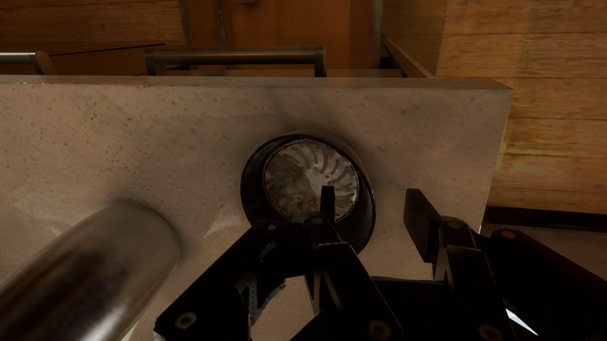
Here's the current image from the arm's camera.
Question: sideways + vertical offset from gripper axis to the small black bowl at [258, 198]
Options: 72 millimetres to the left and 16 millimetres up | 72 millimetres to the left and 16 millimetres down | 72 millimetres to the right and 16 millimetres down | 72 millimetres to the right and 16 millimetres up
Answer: 72 millimetres to the left and 16 millimetres down

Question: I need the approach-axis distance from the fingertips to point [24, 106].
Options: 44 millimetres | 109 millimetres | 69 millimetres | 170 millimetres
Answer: 69 millimetres

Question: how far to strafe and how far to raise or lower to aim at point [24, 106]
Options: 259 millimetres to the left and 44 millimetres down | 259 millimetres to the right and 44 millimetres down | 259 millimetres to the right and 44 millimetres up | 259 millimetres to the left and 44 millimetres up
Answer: 259 millimetres to the left and 44 millimetres up

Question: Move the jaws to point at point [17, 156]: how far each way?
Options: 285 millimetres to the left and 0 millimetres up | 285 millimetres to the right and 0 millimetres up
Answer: 285 millimetres to the left and 0 millimetres up

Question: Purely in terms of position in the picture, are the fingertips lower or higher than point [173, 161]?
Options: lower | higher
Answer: lower

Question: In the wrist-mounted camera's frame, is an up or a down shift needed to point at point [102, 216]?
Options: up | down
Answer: down

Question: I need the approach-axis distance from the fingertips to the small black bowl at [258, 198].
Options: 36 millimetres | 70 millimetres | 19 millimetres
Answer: 36 millimetres

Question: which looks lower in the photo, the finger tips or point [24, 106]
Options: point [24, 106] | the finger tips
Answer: the finger tips

